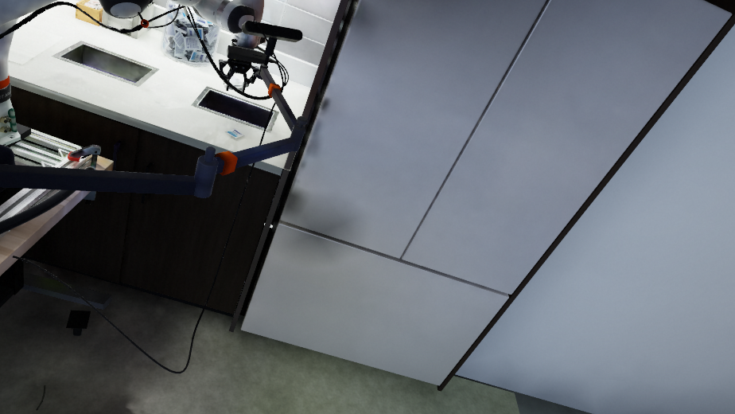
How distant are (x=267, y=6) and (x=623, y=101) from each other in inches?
55.60

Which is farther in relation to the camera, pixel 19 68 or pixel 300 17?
pixel 300 17

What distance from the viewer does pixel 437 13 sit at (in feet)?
4.15

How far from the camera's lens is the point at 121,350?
5.868ft

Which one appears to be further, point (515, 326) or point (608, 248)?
point (515, 326)

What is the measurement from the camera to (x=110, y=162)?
56.41 inches

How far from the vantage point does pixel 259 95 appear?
193.4 centimetres

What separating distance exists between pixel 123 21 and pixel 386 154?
1231 mm

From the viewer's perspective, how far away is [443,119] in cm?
143.5

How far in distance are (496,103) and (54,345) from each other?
173.1 cm

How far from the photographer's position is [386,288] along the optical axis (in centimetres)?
183.1

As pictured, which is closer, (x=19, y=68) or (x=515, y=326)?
(x=19, y=68)

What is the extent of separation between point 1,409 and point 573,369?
2.27m

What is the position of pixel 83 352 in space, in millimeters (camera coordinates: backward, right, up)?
(-1730, -1034, -529)

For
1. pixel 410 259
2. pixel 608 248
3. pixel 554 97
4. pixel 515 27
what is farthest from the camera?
pixel 608 248

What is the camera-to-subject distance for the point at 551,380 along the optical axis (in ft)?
7.67

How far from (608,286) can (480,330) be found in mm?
561

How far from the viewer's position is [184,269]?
184.7 cm

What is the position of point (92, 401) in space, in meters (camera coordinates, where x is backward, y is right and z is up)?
(-1.612, -0.933, -0.660)

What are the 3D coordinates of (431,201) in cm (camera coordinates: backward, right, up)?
(-160.1, 21.2, 2.0)

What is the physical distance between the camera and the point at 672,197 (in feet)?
5.71

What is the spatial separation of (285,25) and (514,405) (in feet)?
6.70

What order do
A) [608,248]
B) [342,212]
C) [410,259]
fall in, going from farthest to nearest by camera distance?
[608,248], [410,259], [342,212]
